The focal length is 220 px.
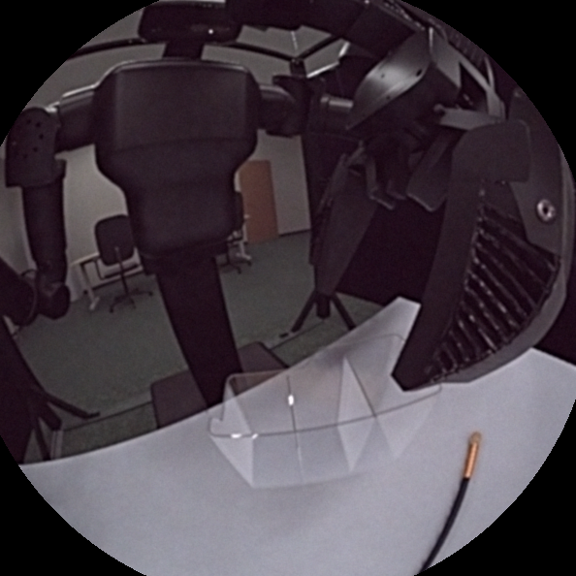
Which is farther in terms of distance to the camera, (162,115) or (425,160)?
(162,115)

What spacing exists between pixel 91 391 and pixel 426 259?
2.399 meters

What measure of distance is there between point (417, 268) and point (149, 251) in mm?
1521

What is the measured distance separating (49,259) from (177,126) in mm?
312

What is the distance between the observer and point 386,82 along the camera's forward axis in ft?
0.202

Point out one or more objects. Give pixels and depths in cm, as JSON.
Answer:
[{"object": "makeup brush", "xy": [475, 435], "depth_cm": 11.3}]

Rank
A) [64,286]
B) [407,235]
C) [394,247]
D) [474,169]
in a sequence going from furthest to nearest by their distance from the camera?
[394,247] > [407,235] > [64,286] > [474,169]

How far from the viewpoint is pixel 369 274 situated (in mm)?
1673

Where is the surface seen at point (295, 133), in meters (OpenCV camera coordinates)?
(0.017, -0.301, 0.349)

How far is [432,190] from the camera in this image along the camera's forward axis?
0.068 meters

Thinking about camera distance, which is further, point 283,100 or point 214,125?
point 283,100

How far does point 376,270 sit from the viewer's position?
160.6 centimetres

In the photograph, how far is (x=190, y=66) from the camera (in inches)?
6.48

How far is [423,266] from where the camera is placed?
1270 millimetres

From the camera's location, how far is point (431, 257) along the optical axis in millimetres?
1205

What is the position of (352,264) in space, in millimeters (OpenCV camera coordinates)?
(547, -202, 1779)

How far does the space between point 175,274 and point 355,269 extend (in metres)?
1.580

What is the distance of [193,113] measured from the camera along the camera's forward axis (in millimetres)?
204
